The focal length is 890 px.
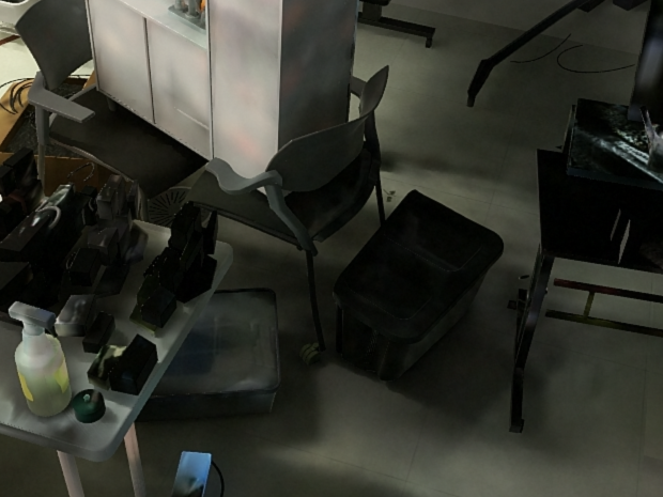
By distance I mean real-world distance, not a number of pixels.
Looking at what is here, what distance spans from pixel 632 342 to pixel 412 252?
78.3cm

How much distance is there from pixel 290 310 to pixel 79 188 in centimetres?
79.4

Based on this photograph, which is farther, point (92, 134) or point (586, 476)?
point (92, 134)

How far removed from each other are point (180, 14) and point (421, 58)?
5.895 ft

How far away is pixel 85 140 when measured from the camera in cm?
269.8

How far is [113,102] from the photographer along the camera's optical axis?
2.791m

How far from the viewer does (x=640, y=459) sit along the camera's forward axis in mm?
2476

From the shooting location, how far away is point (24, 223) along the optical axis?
1.985 m

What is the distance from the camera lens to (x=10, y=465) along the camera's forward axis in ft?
7.942

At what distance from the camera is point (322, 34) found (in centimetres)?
220.6

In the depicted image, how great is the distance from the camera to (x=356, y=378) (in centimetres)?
265.0

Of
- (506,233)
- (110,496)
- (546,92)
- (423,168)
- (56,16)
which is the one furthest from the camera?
(546,92)

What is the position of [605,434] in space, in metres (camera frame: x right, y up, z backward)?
(0.786, -0.533, -2.532)

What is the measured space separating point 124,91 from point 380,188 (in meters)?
0.837

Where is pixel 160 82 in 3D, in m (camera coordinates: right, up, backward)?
(-0.483, 0.471, -2.525)

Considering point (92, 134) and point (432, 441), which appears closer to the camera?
point (432, 441)

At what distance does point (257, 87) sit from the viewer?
2.248 metres
